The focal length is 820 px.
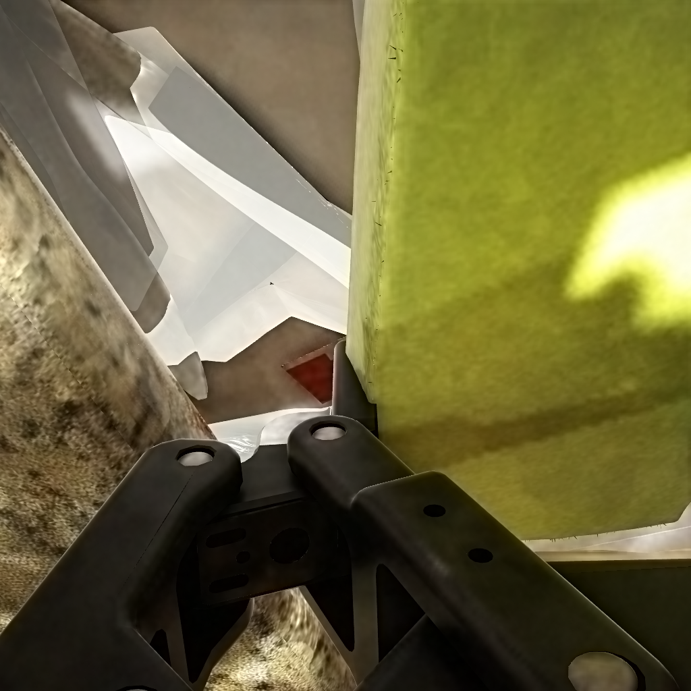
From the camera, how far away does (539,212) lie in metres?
0.109

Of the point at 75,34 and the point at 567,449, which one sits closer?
the point at 567,449

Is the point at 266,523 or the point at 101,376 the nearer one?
the point at 266,523

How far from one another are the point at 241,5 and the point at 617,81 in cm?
15.9

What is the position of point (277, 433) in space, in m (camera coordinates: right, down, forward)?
(-0.011, 0.014, 0.128)

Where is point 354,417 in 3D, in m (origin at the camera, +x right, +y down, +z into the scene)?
(0.001, 0.011, 0.126)

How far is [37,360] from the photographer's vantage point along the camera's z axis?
0.153 metres

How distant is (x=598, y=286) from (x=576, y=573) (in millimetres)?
47

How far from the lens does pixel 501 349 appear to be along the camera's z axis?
126mm

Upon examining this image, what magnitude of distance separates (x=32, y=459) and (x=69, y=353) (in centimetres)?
2.7

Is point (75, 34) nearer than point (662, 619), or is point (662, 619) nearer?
point (662, 619)

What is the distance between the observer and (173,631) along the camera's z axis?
0.095m

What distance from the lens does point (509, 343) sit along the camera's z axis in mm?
125

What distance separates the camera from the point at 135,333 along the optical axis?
0.178 metres

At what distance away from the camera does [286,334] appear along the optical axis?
31.1cm

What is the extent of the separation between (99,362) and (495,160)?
0.095 metres

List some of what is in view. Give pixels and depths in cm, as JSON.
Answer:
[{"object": "translucent plastic packaging", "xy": [239, 177], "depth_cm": 24.8}]

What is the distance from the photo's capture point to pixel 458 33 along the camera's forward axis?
0.090 m
